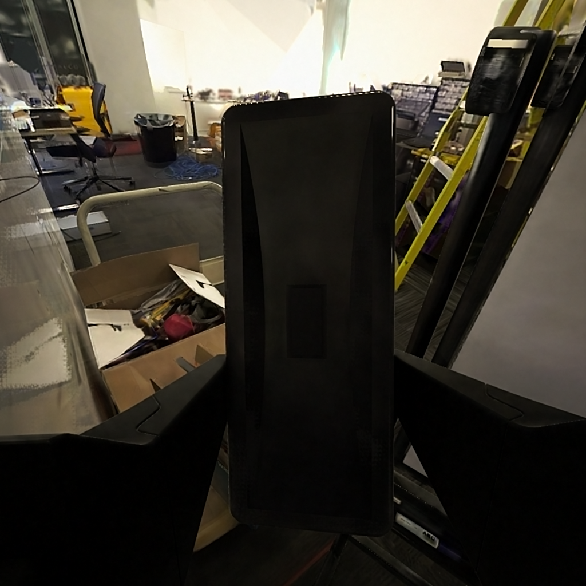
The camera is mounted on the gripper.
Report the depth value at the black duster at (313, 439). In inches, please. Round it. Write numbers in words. Four inches.
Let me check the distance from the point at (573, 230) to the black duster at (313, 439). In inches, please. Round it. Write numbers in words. Thirteen inches.
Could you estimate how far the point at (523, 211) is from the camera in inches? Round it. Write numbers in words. Twelve inches.
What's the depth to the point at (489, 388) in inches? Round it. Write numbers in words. Three inches.
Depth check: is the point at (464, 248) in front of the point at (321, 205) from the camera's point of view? No.
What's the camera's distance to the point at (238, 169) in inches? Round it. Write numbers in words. Four inches.
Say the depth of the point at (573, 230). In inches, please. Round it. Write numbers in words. Eleven inches.
